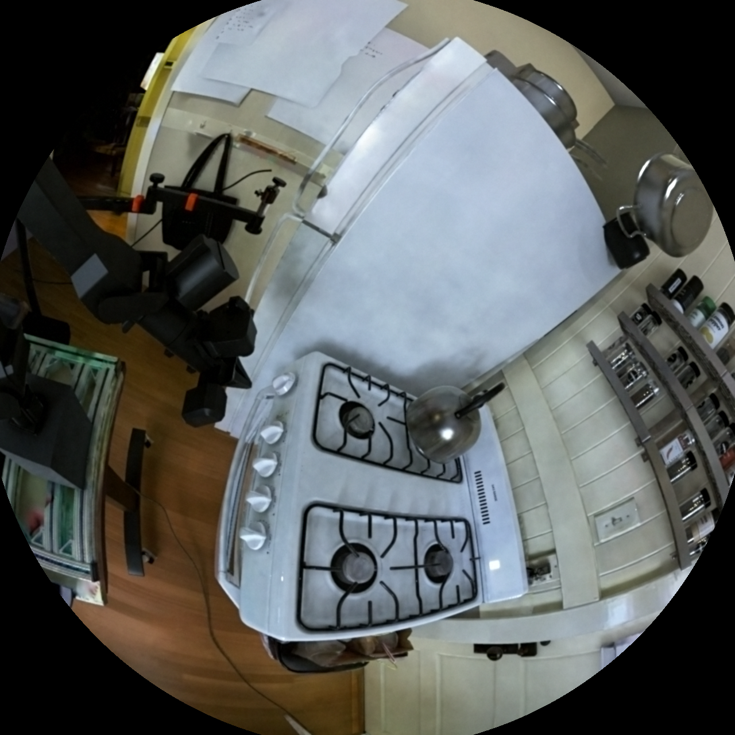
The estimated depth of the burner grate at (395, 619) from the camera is 11.9 in.
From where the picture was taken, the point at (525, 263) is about 20.5 in away.
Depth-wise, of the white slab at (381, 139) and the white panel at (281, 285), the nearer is the white slab.
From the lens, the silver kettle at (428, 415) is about 22.7 in away.
